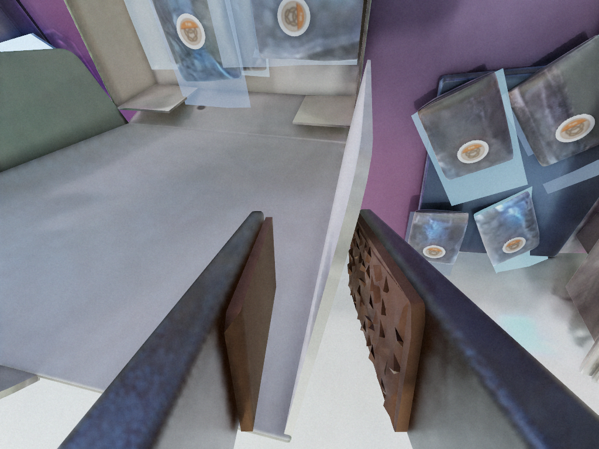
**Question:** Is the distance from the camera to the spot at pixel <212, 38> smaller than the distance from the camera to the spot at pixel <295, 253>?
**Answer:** No.

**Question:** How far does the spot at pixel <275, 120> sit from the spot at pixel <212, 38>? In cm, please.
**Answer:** My estimate is 11.3 cm.

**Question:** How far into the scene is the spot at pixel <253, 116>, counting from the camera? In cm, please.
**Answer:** Maybe 37.0 cm.

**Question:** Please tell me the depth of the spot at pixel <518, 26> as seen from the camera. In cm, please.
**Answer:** 29.6 cm.

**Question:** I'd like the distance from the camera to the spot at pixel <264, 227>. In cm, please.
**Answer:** Around 7.4 cm.

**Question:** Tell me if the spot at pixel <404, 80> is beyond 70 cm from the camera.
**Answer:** No.

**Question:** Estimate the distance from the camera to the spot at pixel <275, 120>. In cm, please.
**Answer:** It's roughly 36.2 cm from the lens.

